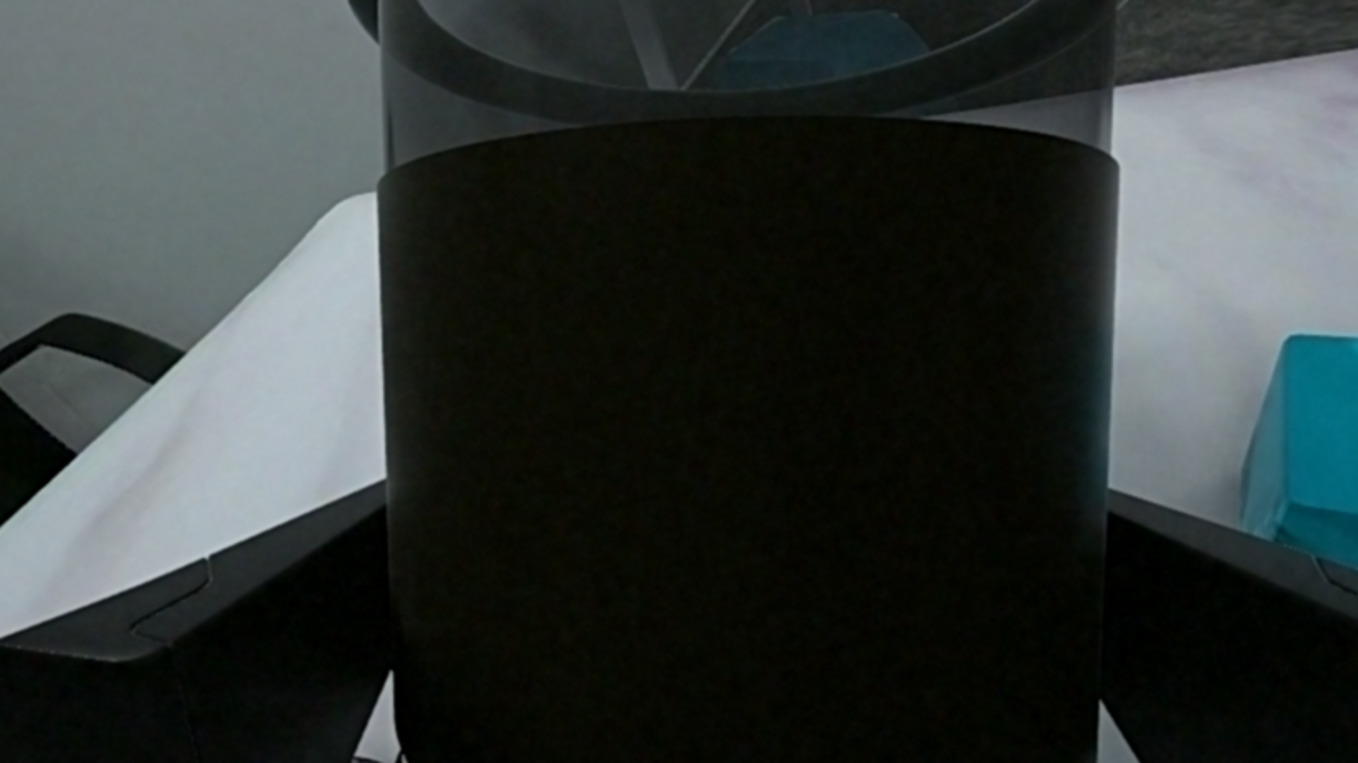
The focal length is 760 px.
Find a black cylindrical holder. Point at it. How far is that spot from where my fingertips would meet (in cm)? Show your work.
Where the fingertips would meet: pixel (715, 508), depth ~ 10.9 cm
Black cylindrical holder: pixel (642, 107), depth ~ 5.6 cm
Ahead = object depth - fingertip depth = 5.6 - 10.9 = -5.3 cm
Right of the fingertips ~ -1.1 cm
Down from the fingertips ~ -4.1 cm
Total distance = sqrt(ahead**2 + right**2 + down**2) = sqrt((-5.3)**2 + (-1.1)**2 + (-4.1)**2) = 6.8 cm
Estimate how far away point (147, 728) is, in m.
0.056
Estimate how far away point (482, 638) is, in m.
0.064
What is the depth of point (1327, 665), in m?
0.062
